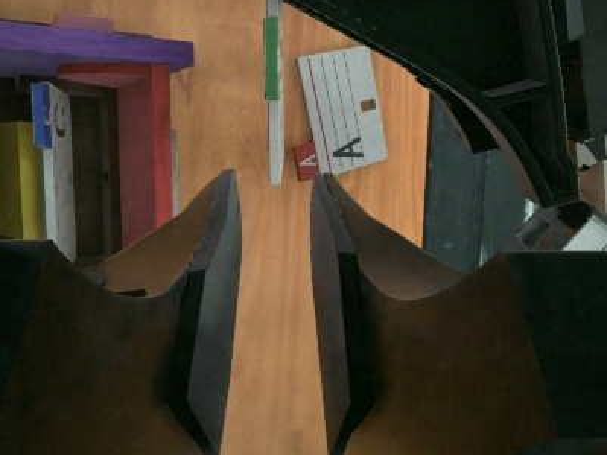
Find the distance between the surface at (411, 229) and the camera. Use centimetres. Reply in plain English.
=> That's 47 cm.
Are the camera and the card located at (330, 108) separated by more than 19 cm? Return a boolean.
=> True
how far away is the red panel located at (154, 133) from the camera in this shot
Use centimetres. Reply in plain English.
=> About 25 cm from the camera.
